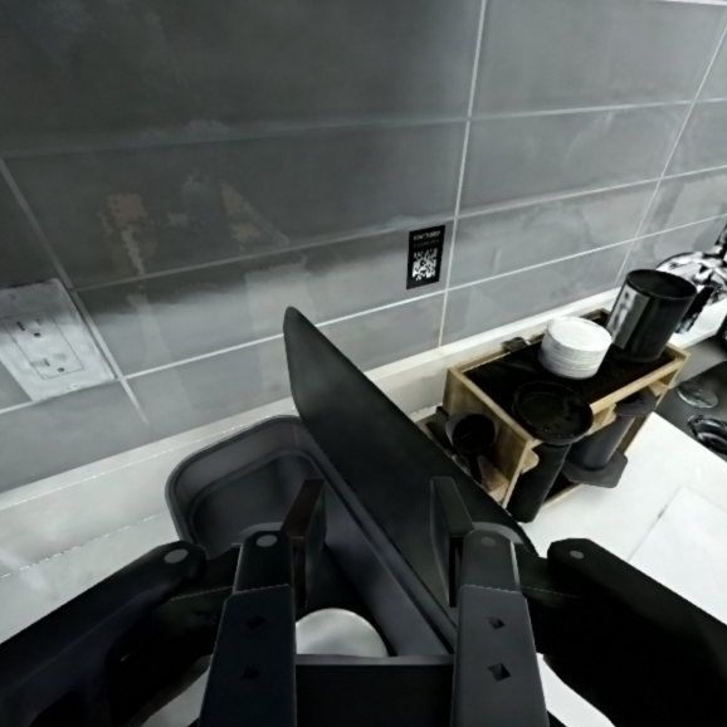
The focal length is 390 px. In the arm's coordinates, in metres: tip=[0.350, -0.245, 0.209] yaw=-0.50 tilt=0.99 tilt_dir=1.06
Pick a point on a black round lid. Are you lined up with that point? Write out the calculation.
Black round lid: pixel (565, 421)
Where the gripper would land, going straight down: (377, 680)
Offset right in the picture: about 0.173 m
Offset up in the picture: about 0.167 m
Picture right, in the arm's axes = (cos(yaw), sin(yaw)) = (cos(-0.50), sin(-0.50)) = (0.878, -0.479)
Picture up, in the arm's axes = (-sin(yaw), cos(yaw)) = (0.479, 0.878)
Move = offset right * picture right + offset up * picture up = 0.173 * (0.878, -0.479) + 0.167 * (0.479, 0.878) = (0.232, 0.064) m
Target = tip + move = (0.350, -0.245) + (0.232, 0.064) = (0.582, -0.181) m
Length of the move = sqrt(0.232^2 + 0.064^2) = 0.241 m
Lined up (within 0.02 m)? 0.241 >= 0.02, so no
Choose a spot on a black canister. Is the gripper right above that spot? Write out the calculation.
Black canister: pixel (644, 292)
Where the gripper would land, going straight down: (377, 680)
Offset right in the picture: about 0.268 m
Offset up in the picture: about 0.269 m
Picture right, in the arm's axes = (cos(yaw), sin(yaw)) = (cos(-0.50), sin(-0.50)) = (0.878, -0.479)
Picture up, in the arm's axes = (-sin(yaw), cos(yaw)) = (0.479, 0.878)
Move = offset right * picture right + offset up * picture up = 0.268 * (0.878, -0.479) + 0.269 * (0.479, 0.878) = (0.364, 0.108) m
Target = tip + move = (0.350, -0.245) + (0.364, 0.108) = (0.714, -0.137) m
Length of the move = sqrt(0.364^2 + 0.108^2) = 0.380 m
Lined up (within 0.02 m)? 0.380 >= 0.02, so no
